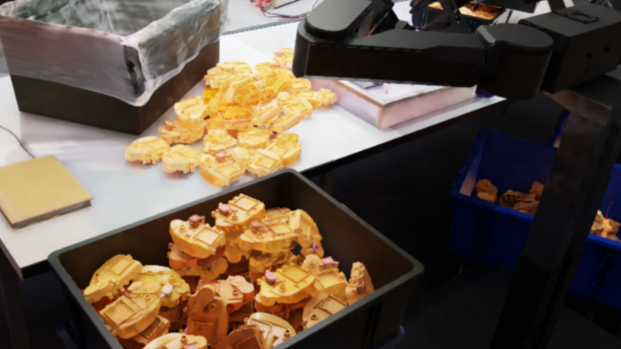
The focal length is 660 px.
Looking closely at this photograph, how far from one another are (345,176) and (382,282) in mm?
1632

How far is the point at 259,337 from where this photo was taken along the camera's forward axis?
3.435 feet

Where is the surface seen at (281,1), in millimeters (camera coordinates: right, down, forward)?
(-106, -642, 2442)

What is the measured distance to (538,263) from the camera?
1.486 meters

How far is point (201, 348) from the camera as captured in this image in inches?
41.93

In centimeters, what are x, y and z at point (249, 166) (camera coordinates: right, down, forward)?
(-13.3, -1.8, 143.1)

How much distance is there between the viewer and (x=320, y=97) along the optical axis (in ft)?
5.729

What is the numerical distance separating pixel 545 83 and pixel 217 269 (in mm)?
724

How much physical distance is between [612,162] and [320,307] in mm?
728

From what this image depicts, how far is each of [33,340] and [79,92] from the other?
861 millimetres

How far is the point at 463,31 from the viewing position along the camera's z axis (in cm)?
228.1

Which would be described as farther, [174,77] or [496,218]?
[496,218]

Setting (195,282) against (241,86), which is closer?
(195,282)

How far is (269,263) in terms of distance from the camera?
1204 millimetres

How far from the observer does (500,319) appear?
1.618 m

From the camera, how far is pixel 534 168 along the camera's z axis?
2.384m
